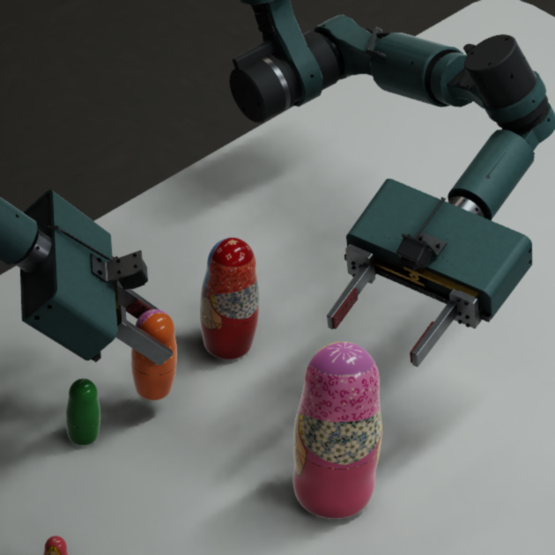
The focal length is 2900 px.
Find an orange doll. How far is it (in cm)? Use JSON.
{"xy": [149, 391], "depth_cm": 266.8}
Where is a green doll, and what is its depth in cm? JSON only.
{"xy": [85, 414], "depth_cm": 263.0}
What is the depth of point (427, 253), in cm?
258.3
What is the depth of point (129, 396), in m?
2.715
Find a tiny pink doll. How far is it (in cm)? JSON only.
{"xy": [54, 543], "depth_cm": 249.0}
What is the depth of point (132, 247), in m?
2.887
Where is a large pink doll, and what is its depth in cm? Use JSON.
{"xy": [331, 432], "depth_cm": 254.0}
